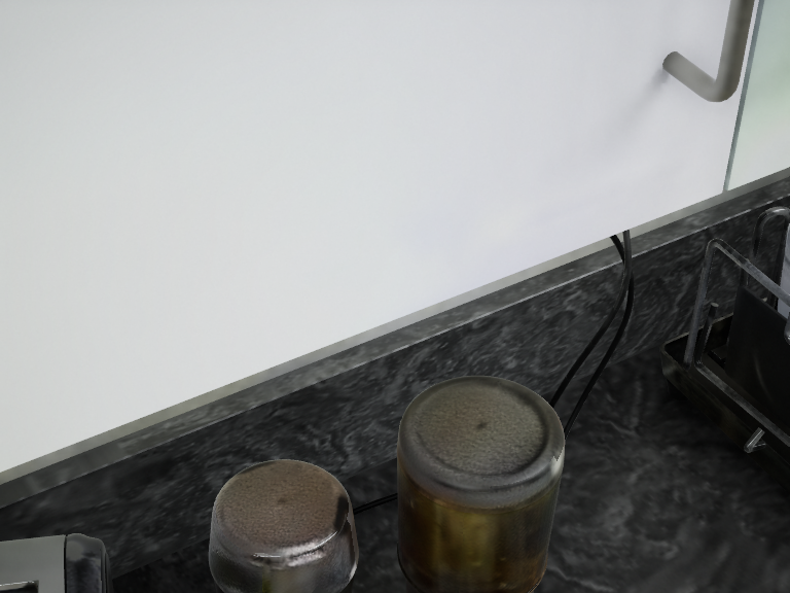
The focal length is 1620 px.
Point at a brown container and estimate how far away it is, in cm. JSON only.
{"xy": [428, 548], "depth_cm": 90.2}
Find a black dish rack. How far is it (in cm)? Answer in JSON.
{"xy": [720, 374], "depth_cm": 120.0}
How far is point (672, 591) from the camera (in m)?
1.07
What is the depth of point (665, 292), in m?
1.22
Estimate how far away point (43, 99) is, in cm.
44.9
